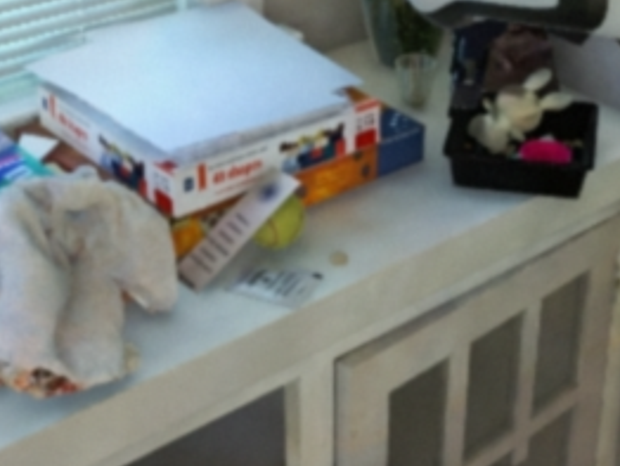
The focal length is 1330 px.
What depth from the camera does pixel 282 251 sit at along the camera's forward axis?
1403 millimetres

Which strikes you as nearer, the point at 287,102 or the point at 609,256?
the point at 287,102

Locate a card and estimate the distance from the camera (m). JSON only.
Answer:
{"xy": [204, 266], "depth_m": 1.356}

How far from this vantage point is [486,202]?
1488 mm

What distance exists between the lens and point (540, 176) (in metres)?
1.477

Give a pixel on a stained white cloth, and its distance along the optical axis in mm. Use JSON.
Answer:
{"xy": [17, 289], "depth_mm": 1164}

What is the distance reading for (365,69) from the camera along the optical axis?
5.881 feet

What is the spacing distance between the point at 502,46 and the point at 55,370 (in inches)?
30.22

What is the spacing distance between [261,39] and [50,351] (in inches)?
21.51

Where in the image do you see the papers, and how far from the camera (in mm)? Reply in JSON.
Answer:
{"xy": [225, 69], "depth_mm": 1497}

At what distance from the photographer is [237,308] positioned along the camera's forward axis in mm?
1317

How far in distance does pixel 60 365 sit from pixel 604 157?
0.727 meters

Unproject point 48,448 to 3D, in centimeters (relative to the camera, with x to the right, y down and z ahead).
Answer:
(-21.6, 17.8, 118.4)

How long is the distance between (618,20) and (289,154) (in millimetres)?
585

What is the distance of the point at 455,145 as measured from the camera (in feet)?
5.036

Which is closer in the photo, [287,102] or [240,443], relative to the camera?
[287,102]

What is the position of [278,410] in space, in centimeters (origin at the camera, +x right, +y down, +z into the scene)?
(-3.9, 23.1, 180.1)

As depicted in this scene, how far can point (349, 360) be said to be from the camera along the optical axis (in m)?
1.425

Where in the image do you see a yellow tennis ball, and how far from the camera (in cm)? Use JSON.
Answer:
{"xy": [285, 230], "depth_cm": 137.5}

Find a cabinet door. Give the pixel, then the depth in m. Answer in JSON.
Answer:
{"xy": [422, 422], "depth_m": 1.557}

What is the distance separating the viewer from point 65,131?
4.892ft
